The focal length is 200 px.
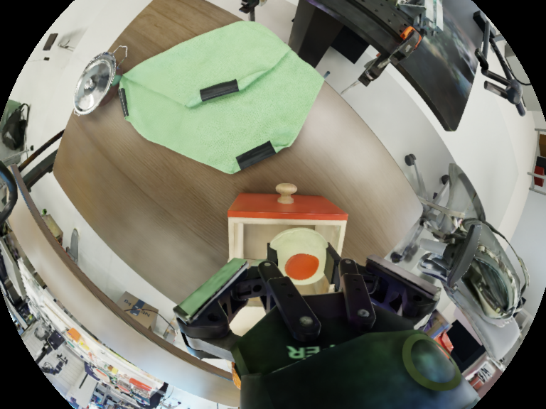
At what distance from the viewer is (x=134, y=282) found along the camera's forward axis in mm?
1122

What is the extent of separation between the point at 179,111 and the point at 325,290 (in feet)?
0.964

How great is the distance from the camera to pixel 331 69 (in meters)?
0.824

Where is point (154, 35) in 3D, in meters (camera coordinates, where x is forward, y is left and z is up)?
(0.187, 0.187, 0.268)

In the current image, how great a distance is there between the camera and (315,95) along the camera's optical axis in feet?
0.752

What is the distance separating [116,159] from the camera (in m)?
0.237

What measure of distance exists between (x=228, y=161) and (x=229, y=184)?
0.031m

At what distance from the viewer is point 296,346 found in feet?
0.198

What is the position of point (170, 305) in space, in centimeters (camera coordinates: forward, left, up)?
(118.3, 75.3, -74.8)

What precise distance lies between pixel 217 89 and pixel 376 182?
257 millimetres

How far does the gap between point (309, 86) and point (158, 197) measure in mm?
264

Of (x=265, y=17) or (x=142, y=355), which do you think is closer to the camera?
(x=142, y=355)

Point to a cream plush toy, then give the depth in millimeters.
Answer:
[298, 257], 145 millimeters

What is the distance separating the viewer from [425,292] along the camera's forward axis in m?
0.079

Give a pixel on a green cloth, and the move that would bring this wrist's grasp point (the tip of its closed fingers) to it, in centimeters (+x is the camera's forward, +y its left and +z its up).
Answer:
[170,96], offset (4.7, 16.4, 19.0)

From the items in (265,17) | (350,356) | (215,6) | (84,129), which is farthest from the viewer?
(265,17)

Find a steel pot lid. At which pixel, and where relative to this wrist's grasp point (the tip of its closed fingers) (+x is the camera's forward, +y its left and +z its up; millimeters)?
(92,79), offset (-3, 306, 237)

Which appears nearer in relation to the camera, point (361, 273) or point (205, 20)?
point (361, 273)

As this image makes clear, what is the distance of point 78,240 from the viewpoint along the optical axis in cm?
101.3

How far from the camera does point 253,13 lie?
267 millimetres
